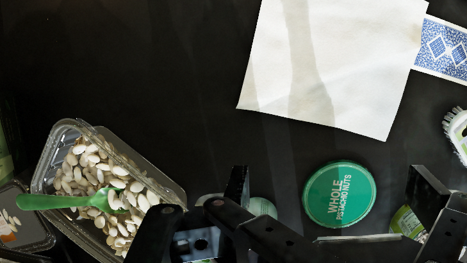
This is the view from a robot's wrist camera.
Query: Find the depth of the green container at (345, 204).
A. 0.174 m
B. 0.353 m
Result: B
Query: Left/right offset of the card at (455, 42) with respect to the end effector?
A. 0.169 m right
B. 0.169 m left
Result: A
Query: How far does the cream napkin at (351, 20) sit to either side of the jaws?
A. 0.046 m left
B. 0.046 m right
Result: B
Query: In a straight line, how far is the green spoon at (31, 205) from the fingertips?
A. 0.699 m
B. 0.076 m
C. 0.333 m
D. 0.159 m
Result: C
Query: The green container at (345, 204) — how much sideways and how much up or down to line up?
A. 0.053 m right / 0.109 m down
B. 0.053 m right / 0.109 m up
C. 0.053 m left / 0.109 m down
D. 0.053 m left / 0.109 m up
Result: A
Query: Tell me whether the cream napkin at (351, 20) is above or below the gripper axis in the wrist view, and how far.
A. 0.095 m down
B. 0.095 m up
Result: B
Query: What's the depth of the cream napkin at (351, 20) in this frame?
A. 0.038 m
B. 0.146 m
C. 0.075 m
D. 0.284 m
Result: D
Query: How far must the end effector move forward until its tips are level with the card at (455, 42)?
A. 0.277 m
B. 0.090 m
C. 0.158 m
Result: C
